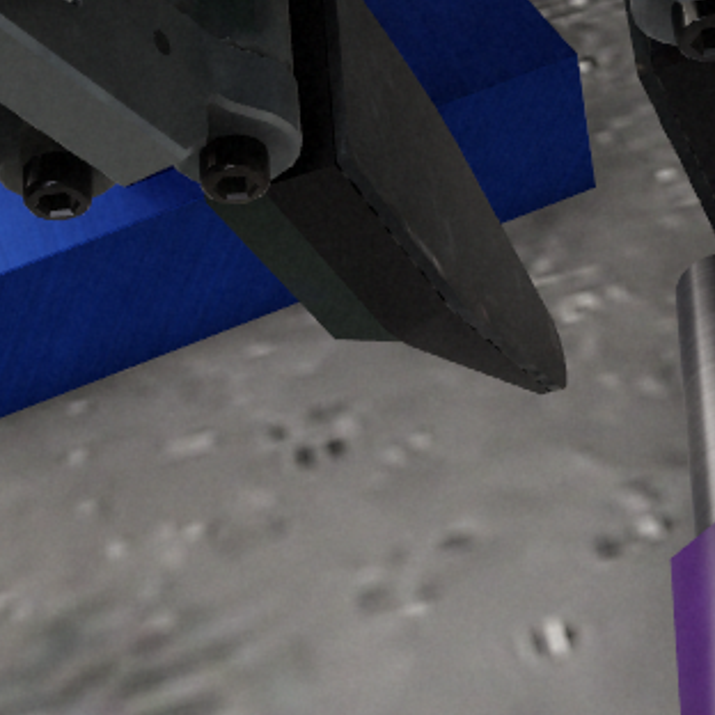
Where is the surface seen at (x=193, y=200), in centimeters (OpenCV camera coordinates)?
(-2.1, -2.0, 23.1)

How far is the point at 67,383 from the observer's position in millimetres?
241

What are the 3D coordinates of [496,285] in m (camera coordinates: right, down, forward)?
(0.013, -0.007, 0.174)

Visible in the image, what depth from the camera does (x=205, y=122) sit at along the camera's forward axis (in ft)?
0.418

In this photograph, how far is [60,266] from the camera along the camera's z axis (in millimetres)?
230

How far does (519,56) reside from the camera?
23.9cm

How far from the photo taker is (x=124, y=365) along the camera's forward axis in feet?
0.796

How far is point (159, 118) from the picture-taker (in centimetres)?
12.2

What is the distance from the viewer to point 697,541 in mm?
185

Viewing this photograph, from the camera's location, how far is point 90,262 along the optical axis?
0.757ft

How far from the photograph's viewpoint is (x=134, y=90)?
12.1 centimetres
